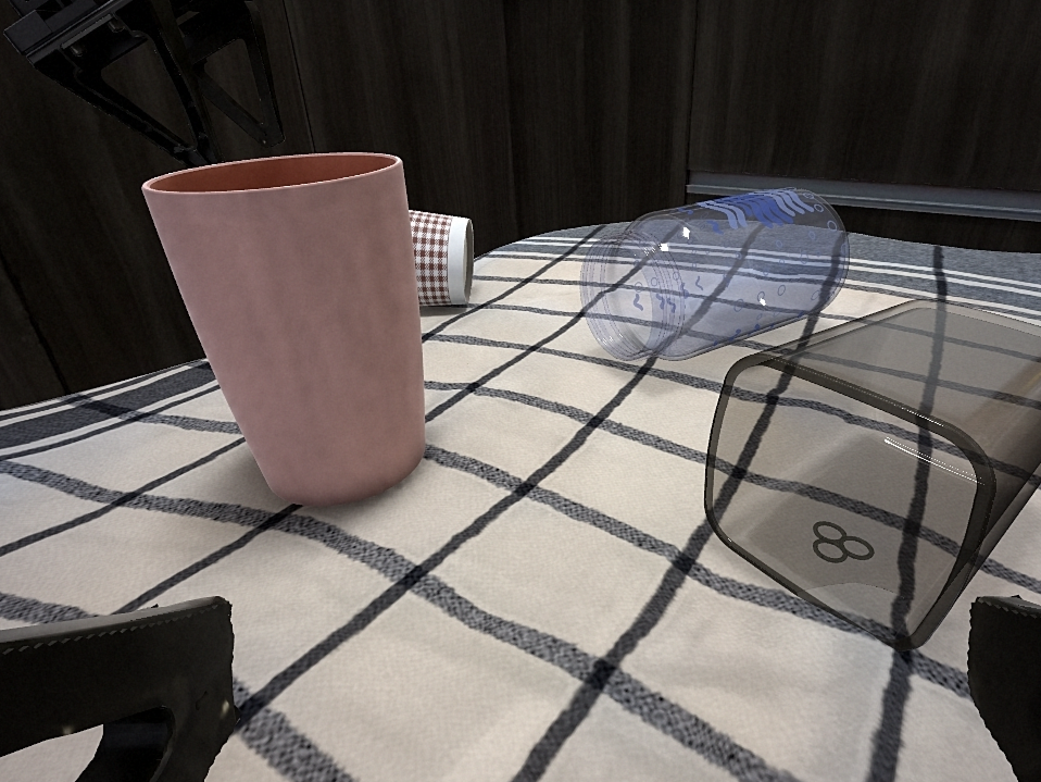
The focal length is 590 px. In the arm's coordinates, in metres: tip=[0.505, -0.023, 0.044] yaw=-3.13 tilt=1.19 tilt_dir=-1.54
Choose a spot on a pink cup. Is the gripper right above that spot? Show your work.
Pink cup: pixel (317, 388)
Where the gripper would land: below the picture
Offset right in the picture ≈ -0.074 m
Offset up in the picture ≈ 0.104 m
Picture right, in the arm's axes = (cos(yaw), sin(yaw)) = (cos(-3.13), sin(-3.13)) = (-1.000, -0.012)
Picture up, in the arm's axes = (-sin(yaw), cos(yaw)) = (0.012, -1.000)
Move = offset right × picture right + offset up × picture up = -0.074 × (-1.000, -0.012) + 0.104 × (0.012, -1.000) = (0.075, -0.103) m
Goal = tip + move = (0.505, -0.023) + (0.075, -0.103) = (0.580, -0.126) m
Length of the move = √(0.075² + (-0.103)²) = 0.127 m
Lined up (within 0.02 m)? 0.127 ≥ 0.02, so no
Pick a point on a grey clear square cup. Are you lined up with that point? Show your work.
Grey clear square cup: pixel (890, 407)
Where the gripper would land: below the picture
Offset right in the picture ≈ 0.067 m
Offset up in the picture ≈ 0.059 m
Picture right, in the arm's axes = (cos(yaw), sin(yaw)) = (cos(-3.13), sin(-3.13)) = (-1.000, -0.012)
Picture up, in the arm's axes = (-sin(yaw), cos(yaw)) = (0.012, -1.000)
Move = offset right × picture right + offset up × picture up = 0.067 × (-1.000, -0.012) + 0.059 × (0.012, -1.000) = (-0.066, -0.060) m
Goal = tip + move = (0.505, -0.023) + (-0.066, -0.060) = (0.439, -0.083) m
Length of the move = √((-0.066)² + (-0.060)²) = 0.089 m
Lined up (within 0.02 m)? 0.089 ≥ 0.02, so no
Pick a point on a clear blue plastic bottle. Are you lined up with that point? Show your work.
Clear blue plastic bottle: pixel (798, 248)
Where the gripper would land: below the picture
Offset right in the picture ≈ 0.110 m
Offset up in the picture ≈ 0.218 m
Picture right, in the arm's axes = (cos(yaw), sin(yaw)) = (cos(-3.13), sin(-3.13)) = (-1.000, -0.012)
Picture up, in the arm's axes = (-sin(yaw), cos(yaw)) = (0.012, -1.000)
Move = offset right × picture right + offset up × picture up = 0.110 × (-1.000, -0.012) + 0.218 × (0.012, -1.000) = (-0.107, -0.219) m
Goal = tip + move = (0.505, -0.023) + (-0.107, -0.219) = (0.398, -0.242) m
Length of the move = √((-0.107)² + (-0.219)²) = 0.244 m
Lined up (within 0.02 m)? 0.244 ≥ 0.02, so no
